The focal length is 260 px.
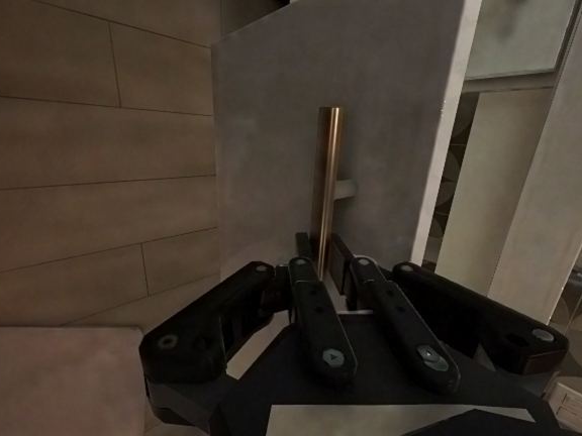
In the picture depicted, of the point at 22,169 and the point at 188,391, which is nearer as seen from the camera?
the point at 188,391

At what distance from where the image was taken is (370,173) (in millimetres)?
149

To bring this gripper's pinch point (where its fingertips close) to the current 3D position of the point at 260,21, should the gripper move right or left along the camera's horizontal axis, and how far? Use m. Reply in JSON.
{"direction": "left", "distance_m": 0.040}

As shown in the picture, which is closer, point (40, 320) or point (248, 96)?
point (248, 96)

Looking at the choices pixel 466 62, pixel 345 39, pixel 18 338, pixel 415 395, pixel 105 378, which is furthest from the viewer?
pixel 105 378

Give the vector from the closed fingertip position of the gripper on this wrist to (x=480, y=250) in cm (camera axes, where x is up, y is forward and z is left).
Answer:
(-3.2, 23.4, -28.1)

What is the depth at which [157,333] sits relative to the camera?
0.249ft

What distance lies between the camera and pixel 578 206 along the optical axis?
294 mm

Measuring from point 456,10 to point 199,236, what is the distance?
3.105 feet

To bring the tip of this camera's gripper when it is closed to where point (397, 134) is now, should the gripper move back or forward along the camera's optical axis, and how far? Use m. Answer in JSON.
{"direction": "back", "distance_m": 0.033}

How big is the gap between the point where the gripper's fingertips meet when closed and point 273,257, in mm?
84

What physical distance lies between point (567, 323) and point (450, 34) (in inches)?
37.53

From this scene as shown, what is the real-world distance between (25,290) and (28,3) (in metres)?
0.662

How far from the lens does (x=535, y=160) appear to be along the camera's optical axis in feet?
1.032

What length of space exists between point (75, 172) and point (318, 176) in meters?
0.785

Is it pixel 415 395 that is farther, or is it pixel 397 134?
pixel 397 134

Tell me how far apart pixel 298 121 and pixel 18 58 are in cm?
74.9

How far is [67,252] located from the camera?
700 mm

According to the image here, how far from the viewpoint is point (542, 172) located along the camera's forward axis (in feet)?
1.023

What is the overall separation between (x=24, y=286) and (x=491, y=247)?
3.379 feet

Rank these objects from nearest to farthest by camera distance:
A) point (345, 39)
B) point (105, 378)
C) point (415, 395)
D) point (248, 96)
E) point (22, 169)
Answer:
point (415, 395), point (345, 39), point (248, 96), point (22, 169), point (105, 378)

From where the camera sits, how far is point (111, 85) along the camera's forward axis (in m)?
0.669

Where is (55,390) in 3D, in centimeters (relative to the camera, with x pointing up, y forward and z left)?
(-50.6, 75.9, 69.3)

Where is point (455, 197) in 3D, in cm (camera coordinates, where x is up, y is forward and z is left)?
(3.4, 41.4, -26.6)

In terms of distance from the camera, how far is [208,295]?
0.307ft

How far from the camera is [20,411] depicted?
0.717 metres

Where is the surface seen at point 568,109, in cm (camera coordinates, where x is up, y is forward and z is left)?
(12.2, 28.7, -31.3)
